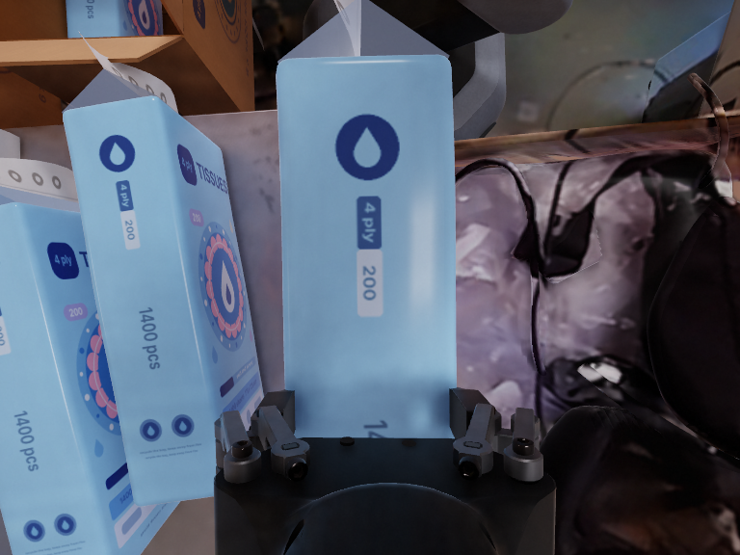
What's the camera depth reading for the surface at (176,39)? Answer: 0.462 metres
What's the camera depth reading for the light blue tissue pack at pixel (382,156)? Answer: 0.193 metres
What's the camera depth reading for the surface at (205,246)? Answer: 0.378 metres
